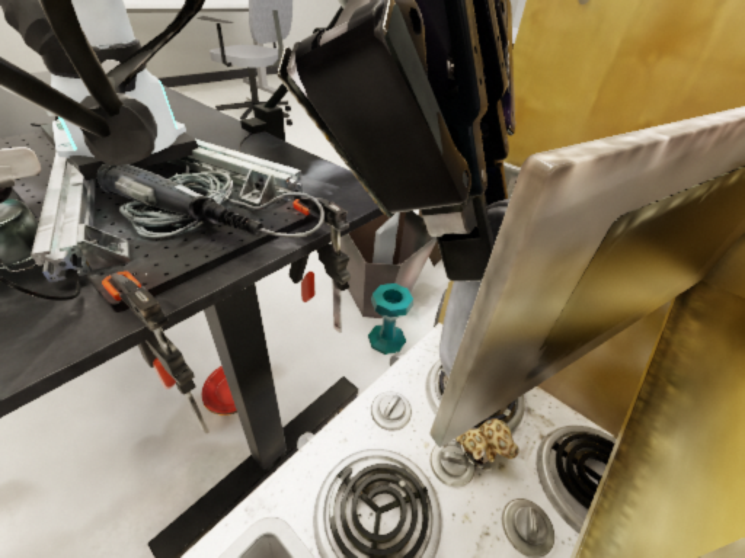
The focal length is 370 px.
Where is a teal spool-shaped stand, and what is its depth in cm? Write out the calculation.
Pixel: (390, 337)
Edge pixels: (388, 354), (393, 283)
Span in pixels = √((393 - 388)² + (354 - 283)²) = 71 px
Actual span ≈ 24.9 cm
Depth = focal length × actual span / span in pixels = 370 × 24.9 / 71 = 129.8 cm
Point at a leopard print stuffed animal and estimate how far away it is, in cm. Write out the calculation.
Pixel: (485, 443)
Edge pixels: (470, 454), (510, 434)
Span in pixels = √((510 - 470)² + (454 - 434)²) = 45 px
Actual span ≈ 5.1 cm
Depth = focal length × actual span / span in pixels = 370 × 5.1 / 45 = 41.9 cm
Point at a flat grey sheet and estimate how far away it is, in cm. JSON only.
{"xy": [381, 239], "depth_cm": 117.4}
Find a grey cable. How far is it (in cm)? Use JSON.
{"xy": [191, 179], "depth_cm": 56.1}
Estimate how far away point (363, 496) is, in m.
0.390
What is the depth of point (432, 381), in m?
0.506
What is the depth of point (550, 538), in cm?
37.9
